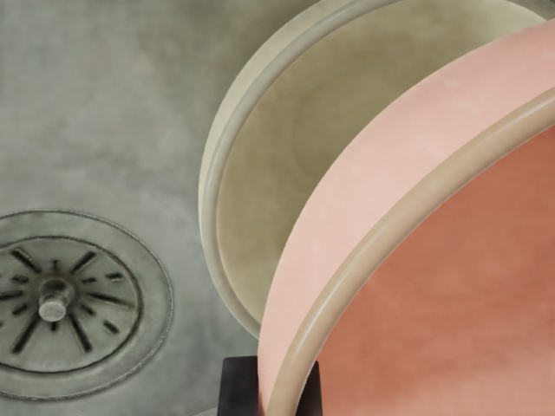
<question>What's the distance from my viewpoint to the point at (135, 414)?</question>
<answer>32.7 centimeters</answer>
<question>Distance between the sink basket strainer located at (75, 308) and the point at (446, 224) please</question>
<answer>21.1 centimeters</answer>
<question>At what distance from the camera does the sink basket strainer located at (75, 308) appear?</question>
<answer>31.0 centimeters</answer>
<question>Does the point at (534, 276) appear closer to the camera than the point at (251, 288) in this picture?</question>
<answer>yes</answer>
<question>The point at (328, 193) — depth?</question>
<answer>10.4 centimeters</answer>
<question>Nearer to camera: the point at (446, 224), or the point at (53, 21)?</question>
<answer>the point at (446, 224)</answer>
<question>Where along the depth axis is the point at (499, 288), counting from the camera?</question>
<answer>19.3 centimeters</answer>
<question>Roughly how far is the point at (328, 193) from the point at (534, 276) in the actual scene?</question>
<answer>11.8 centimeters</answer>
